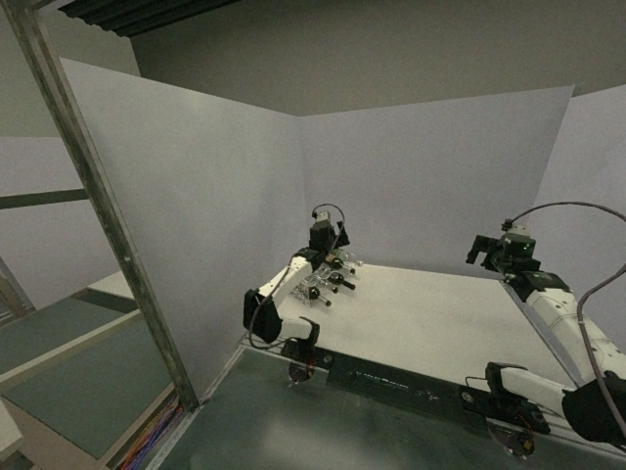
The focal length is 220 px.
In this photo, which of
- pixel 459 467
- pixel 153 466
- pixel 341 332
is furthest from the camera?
pixel 341 332

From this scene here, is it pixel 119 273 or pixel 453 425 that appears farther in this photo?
pixel 119 273

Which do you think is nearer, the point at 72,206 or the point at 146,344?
the point at 146,344

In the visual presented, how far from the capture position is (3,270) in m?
1.147

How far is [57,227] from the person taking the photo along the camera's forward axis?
4.075ft

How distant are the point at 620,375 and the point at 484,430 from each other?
40.1 centimetres

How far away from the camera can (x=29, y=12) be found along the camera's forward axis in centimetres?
33.0

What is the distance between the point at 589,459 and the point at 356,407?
0.562m

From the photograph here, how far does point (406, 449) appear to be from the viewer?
56.5 centimetres

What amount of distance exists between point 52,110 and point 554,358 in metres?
1.515

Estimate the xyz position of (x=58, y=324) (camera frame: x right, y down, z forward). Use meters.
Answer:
(-1.280, 0.450, 1.081)

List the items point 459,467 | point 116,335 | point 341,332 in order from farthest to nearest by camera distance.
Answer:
1. point 116,335
2. point 341,332
3. point 459,467

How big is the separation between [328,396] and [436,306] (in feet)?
2.202

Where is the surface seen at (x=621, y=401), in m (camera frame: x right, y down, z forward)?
(0.467, 0.253, 0.326)

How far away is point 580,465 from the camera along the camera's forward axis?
1.708 feet

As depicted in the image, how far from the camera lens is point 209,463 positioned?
56.2 centimetres

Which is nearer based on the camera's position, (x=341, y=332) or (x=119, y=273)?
(x=341, y=332)

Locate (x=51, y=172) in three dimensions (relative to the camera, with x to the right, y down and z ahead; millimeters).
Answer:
(-1465, -348, 1205)

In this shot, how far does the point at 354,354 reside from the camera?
0.829m

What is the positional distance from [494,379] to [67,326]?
1.782 meters

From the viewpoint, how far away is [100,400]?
28.61 inches

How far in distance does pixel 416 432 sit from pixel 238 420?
1.688ft

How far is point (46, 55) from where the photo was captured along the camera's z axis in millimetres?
349
